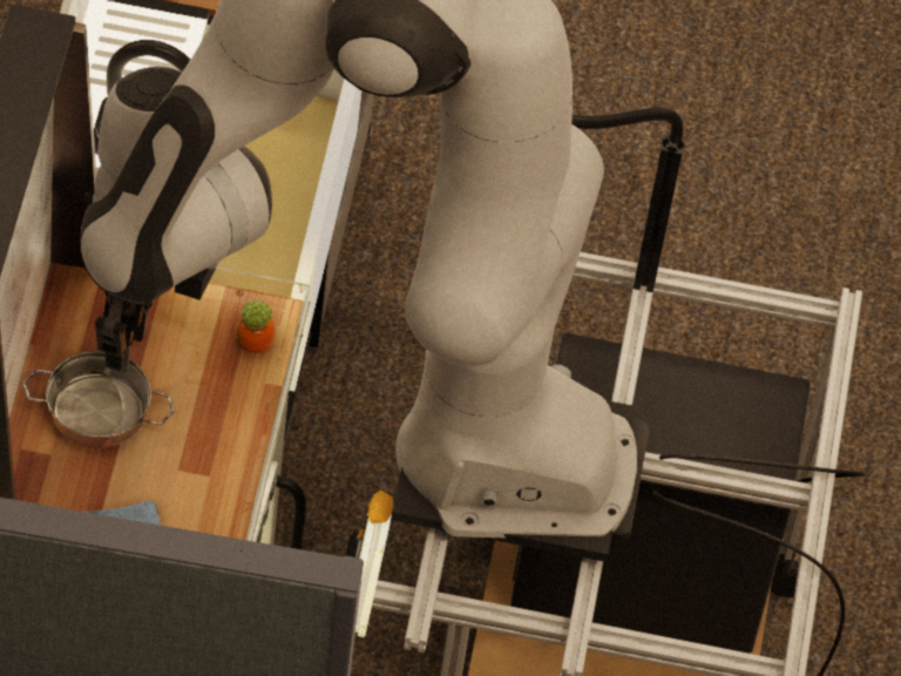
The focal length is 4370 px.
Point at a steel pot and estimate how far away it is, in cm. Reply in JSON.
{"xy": [117, 411], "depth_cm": 411.0}
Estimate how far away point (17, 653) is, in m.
3.918
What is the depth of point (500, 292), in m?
3.718
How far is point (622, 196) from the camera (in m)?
4.963
